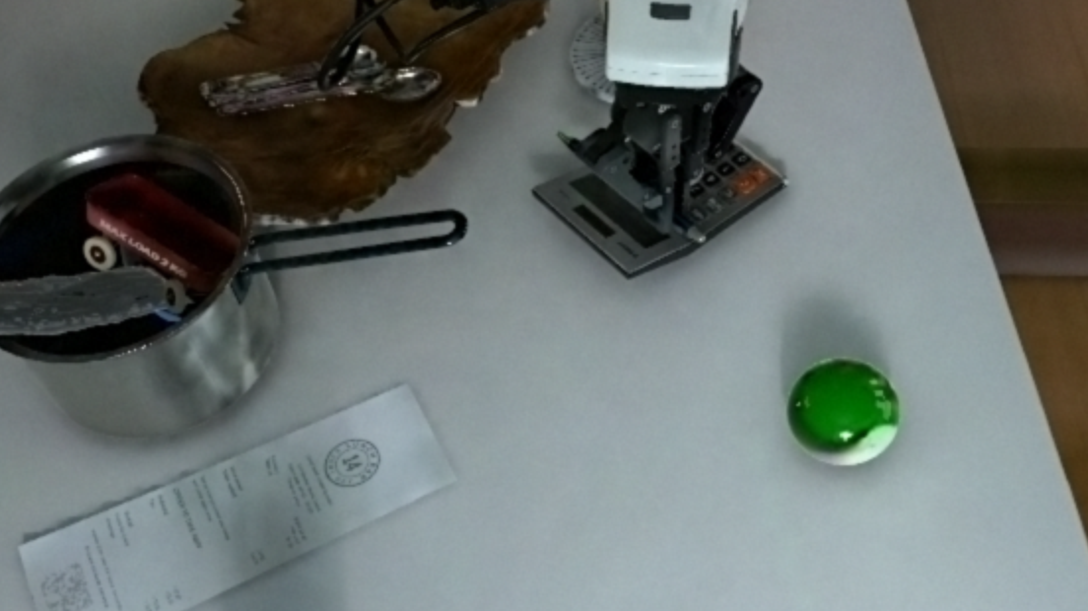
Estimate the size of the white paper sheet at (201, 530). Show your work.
Actual span ≈ 24.6 cm
Endpoints: (35, 610), (427, 422)
Apparent span = √((427 - 35)² + (610 - 422)²) = 435 px
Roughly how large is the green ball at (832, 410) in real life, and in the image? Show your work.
Actual span ≈ 6.6 cm
Endpoints: (786, 410), (900, 410)
Apparent span = 900 - 786 = 114 px
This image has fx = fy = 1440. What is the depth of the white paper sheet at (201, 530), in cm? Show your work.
Distance from the camera = focal length · actual span / apparent span = 1440 · 24.6 / 435 = 81.4 cm
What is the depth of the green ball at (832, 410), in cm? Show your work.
Distance from the camera = focal length · actual span / apparent span = 1440 · 6.6 / 114 = 83.4 cm
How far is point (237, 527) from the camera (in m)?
0.853
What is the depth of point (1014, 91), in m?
2.043
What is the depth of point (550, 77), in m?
1.062
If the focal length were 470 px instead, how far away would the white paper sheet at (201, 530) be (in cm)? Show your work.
Distance from the camera = focal length · actual span / apparent span = 470 · 24.6 / 435 = 26.6 cm
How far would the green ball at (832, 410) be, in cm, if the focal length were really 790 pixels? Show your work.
Distance from the camera = focal length · actual span / apparent span = 790 · 6.6 / 114 = 45.7 cm
